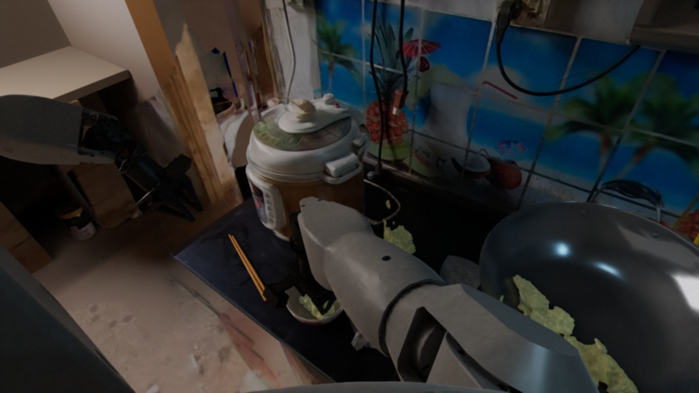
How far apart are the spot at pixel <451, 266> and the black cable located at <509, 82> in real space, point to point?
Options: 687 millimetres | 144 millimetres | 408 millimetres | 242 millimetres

408 millimetres

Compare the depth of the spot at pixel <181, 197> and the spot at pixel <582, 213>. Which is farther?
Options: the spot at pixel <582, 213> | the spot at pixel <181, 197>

the spot at pixel <181, 197>

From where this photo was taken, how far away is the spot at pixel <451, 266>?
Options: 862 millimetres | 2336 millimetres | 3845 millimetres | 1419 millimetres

862 millimetres

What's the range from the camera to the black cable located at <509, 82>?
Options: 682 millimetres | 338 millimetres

682 millimetres

